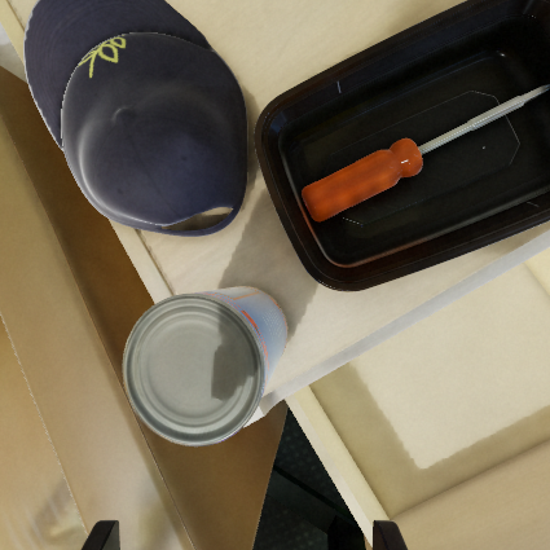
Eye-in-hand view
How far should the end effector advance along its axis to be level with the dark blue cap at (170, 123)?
The gripper's remaining advance to be level with the dark blue cap is 0.108 m.
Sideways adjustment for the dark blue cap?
For the fingers to line up with the dark blue cap, the hand should shift 0.054 m to the left.
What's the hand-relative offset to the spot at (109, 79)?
The arm brings its fingertips to the spot at (109, 79) by translating the gripper 0.114 m to the left, 0.225 m up and 0.155 m forward.
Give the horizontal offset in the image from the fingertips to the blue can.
Relative to the jaws, the side-to-side position of the blue can is 0.023 m to the left.
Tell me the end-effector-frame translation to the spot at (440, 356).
Using the gripper's own axes, the move from the fingertips to the spot at (440, 356) is 0.233 m to the right, 0.053 m down and 0.285 m forward.
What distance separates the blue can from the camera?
The range from the camera to the blue can is 0.165 m.
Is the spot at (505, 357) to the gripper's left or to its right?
Measured against the claw, the spot at (505, 357) lies right.
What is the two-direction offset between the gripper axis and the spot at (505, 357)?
The sideways and vertical offset from the gripper's axis to the spot at (505, 357) is 0.305 m to the right and 0.050 m down.
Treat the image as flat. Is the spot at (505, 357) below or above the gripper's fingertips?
In the image, the spot at (505, 357) is above the gripper's fingertips.
